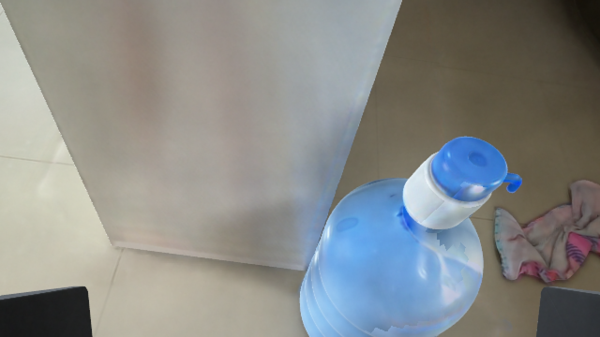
Depth reading at the point at [371, 256]? roughly 68.6 centimetres
Depth reading at the point at [412, 274]? roughly 66.8 centimetres
Depth reading at the point at [73, 250]? roughly 102.5 centimetres
Depth reading at the point at [394, 141]? roughly 132.8 centimetres
Depth reading at the point at [481, 22]? roughly 172.7 centimetres
